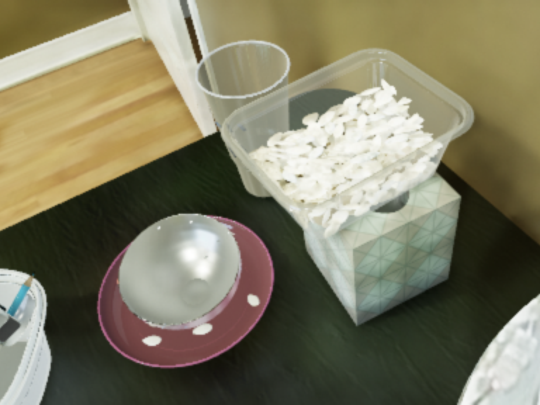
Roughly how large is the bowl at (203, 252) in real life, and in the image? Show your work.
True span ~ 12.1 cm
Edges: (119, 271), (240, 271)
Span in the image = 240 - 119 = 121 px
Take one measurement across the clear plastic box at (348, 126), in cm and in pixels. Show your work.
True span ~ 13.8 cm
Edges: (316, 71), (391, 199)
Span in the image = sqrt((391 - 316)**2 + (199 - 71)**2) = 148 px
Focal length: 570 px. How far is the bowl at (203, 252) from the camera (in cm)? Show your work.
Depth = focal length * true span / span in the image = 570 * 12.1 / 121 = 57.0 cm
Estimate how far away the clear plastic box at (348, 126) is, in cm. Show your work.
Depth = focal length * true span / span in the image = 570 * 13.8 / 148 = 53.1 cm
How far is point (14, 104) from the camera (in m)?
2.091
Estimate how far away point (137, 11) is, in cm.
219.4
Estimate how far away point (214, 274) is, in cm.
61.5
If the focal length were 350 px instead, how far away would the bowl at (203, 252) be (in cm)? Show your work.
Depth = focal length * true span / span in the image = 350 * 12.1 / 121 = 35.0 cm
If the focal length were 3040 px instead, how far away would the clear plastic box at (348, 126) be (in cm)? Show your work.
Depth = focal length * true span / span in the image = 3040 * 13.8 / 148 = 283.5 cm
